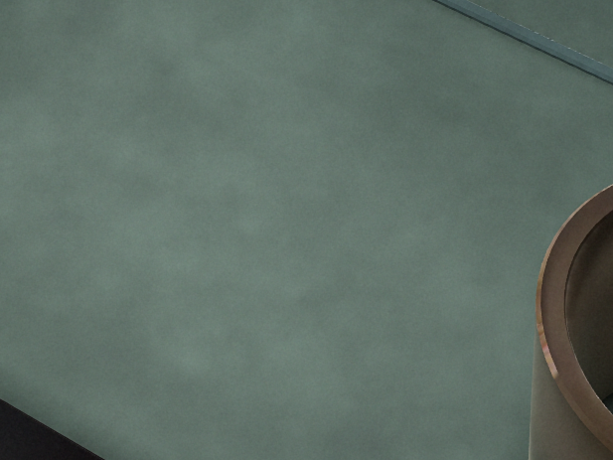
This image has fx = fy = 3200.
Relative to the camera, is pixel (x=556, y=213) nearer than pixel (x=564, y=382)?
Options: Yes | No

No

Pixel (x=253, y=417) — depth?
Options: 1.18 metres | 0.72 metres | 3.22 metres | 1.95 metres

0.72 metres

From the camera's point of view, how much farther is pixel (x=529, y=273) than pixel (x=578, y=439)?
Options: 0.10 metres | 0.22 metres | 0.15 metres | 0.33 metres

0.10 metres

